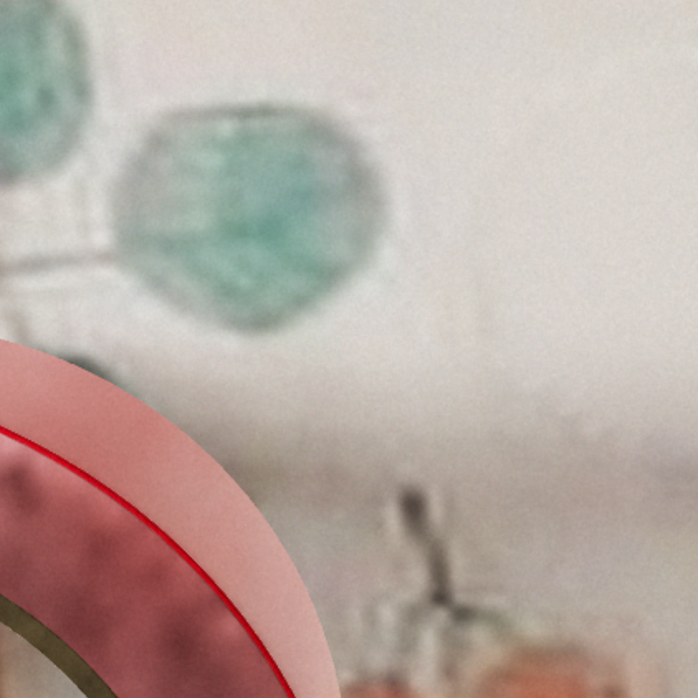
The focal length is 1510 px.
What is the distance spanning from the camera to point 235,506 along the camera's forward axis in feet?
0.506

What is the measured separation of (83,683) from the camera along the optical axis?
12.1 cm

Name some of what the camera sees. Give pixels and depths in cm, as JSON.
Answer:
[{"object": "red tape roll", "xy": [136, 602], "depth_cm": 12.1}]

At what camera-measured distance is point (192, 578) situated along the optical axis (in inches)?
4.74

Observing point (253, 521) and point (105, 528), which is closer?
point (105, 528)

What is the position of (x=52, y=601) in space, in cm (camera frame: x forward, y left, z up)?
(12.0, 2.4, -2.0)

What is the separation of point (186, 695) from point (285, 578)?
0.034 metres

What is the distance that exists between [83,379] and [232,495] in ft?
0.065

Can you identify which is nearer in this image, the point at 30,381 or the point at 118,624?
the point at 118,624

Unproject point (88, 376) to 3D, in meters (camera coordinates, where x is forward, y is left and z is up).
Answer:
(0.160, 0.028, -0.003)

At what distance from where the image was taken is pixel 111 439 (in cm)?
13.7

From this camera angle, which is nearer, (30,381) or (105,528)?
(105,528)

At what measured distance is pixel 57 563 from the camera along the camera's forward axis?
12.0 cm

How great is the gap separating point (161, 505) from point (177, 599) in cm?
1.0

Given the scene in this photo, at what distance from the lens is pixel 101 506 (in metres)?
0.120

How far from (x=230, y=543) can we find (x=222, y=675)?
0.019m

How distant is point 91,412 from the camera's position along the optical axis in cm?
14.3

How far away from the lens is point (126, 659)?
0.397 feet
